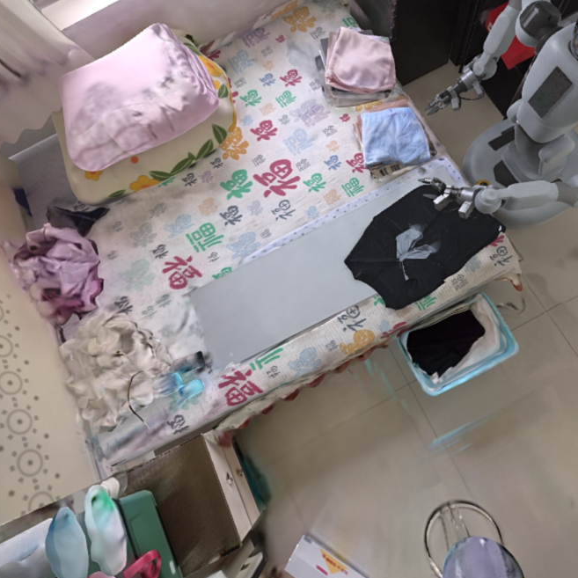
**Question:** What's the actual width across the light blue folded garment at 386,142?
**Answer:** Around 30 centimeters, I'd say.

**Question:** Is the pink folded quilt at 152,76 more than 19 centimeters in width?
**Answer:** yes

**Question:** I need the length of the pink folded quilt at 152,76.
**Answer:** It measures roughly 69 centimeters.

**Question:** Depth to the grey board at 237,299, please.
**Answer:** Around 200 centimeters.

